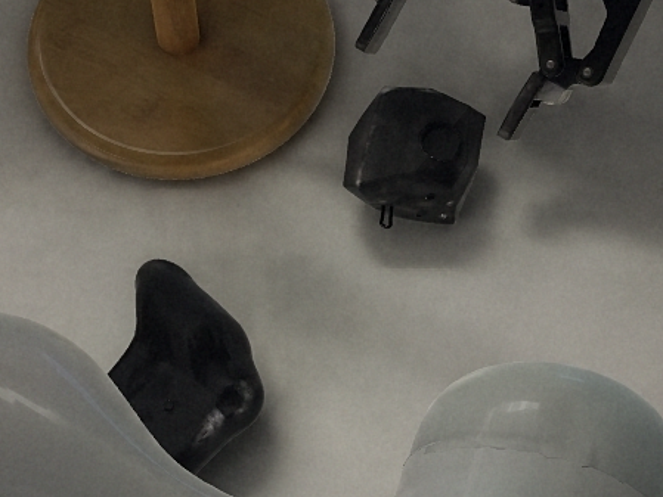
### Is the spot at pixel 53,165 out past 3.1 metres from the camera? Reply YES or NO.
NO

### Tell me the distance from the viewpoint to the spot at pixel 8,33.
About 1.27 metres

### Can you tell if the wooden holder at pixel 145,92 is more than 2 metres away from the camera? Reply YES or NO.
NO

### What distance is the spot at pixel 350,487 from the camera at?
About 1.14 metres

